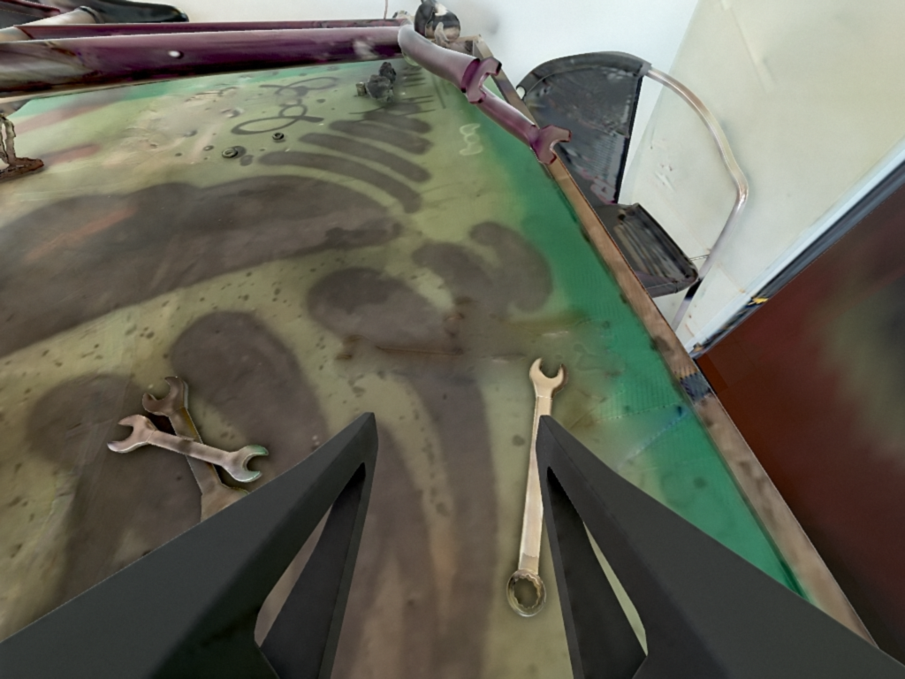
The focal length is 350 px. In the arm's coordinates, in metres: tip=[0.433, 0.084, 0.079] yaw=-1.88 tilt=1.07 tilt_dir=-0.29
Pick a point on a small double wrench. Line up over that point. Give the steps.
Small double wrench: pixel (181, 445)
Spot straight below the gripper: (464, 500)
Gap right in the picture ~ -0.226 m
Gap up in the picture ~ 0.034 m
Picture right, in the arm's axes = (cos(yaw), sin(yaw)) = (cos(-1.88), sin(-1.88)) = (-0.304, -0.953)
Picture up, in the arm's axes = (-sin(yaw), cos(yaw)) = (0.953, -0.304)
Move = gap right * picture right + gap up * picture up = -0.226 * (-0.304, -0.953) + 0.034 * (0.953, -0.304) = (0.101, 0.205) m
Target = tip + move = (0.433, 0.084) + (0.101, 0.205) = (0.534, 0.289) m
Length of the move = sqrt(0.101**2 + 0.205**2) = 0.229 m
Lined up already (within 0.02 m)? 0.229 >= 0.02, so no
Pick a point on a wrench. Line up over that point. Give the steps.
Wrench: pixel (177, 397)
Spot straight below the gripper: (464, 500)
Gap right in the picture ~ -0.252 m
Gap up in the picture ~ 0.075 m
Picture right, in the arm's axes = (cos(yaw), sin(yaw)) = (cos(-1.88), sin(-1.88)) = (-0.304, -0.953)
Picture up, in the arm's axes = (-sin(yaw), cos(yaw)) = (0.953, -0.304)
Move = gap right * picture right + gap up * picture up = -0.252 * (-0.304, -0.953) + 0.075 * (0.953, -0.304) = (0.148, 0.217) m
Target = tip + move = (0.433, 0.084) + (0.148, 0.217) = (0.581, 0.301) m
Length of the move = sqrt(0.148**2 + 0.217**2) = 0.263 m
Lined up already (within 0.02 m)? 0.263 >= 0.02, so no
